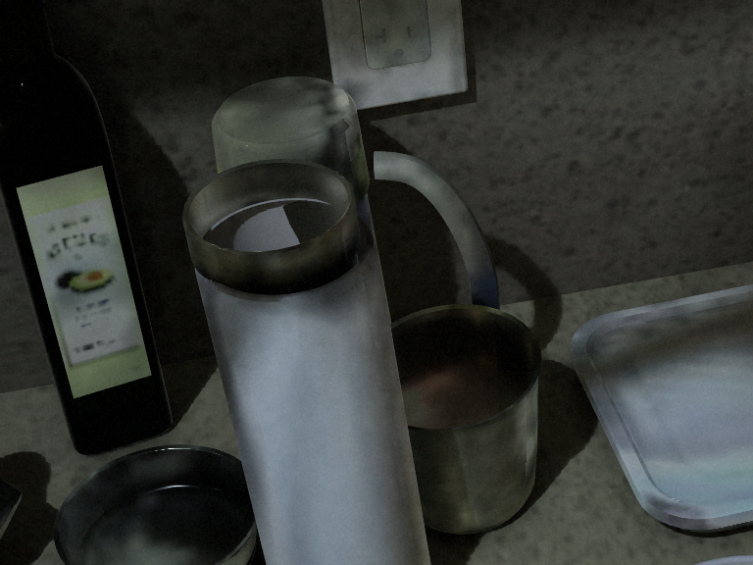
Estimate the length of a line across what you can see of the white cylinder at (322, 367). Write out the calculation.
Actual span ~ 7.3 cm
Endpoints: (223, 390), (394, 351)
Apparent span = sqrt((394 - 223)**2 + (390 - 351)**2) = 175 px
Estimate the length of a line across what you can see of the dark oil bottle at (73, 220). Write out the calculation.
Actual span ~ 5.5 cm
Endpoints: (12, 235), (124, 209)
Apparent span = sqrt((124 - 12)**2 + (235 - 209)**2) = 115 px
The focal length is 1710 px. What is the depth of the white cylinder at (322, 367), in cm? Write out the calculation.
Depth = focal length * actual span / apparent span = 1710 * 7.3 / 175 = 71.3 cm
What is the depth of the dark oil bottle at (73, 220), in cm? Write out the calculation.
Depth = focal length * actual span / apparent span = 1710 * 5.5 / 115 = 81.8 cm
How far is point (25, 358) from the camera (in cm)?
95.0
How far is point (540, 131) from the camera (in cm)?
93.4
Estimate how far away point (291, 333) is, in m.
0.677
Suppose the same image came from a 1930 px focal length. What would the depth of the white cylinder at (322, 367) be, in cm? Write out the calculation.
Depth = focal length * actual span / apparent span = 1930 * 7.3 / 175 = 80.5 cm
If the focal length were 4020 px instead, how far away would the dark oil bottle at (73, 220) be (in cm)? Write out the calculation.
Depth = focal length * actual span / apparent span = 4020 * 5.5 / 115 = 192.3 cm
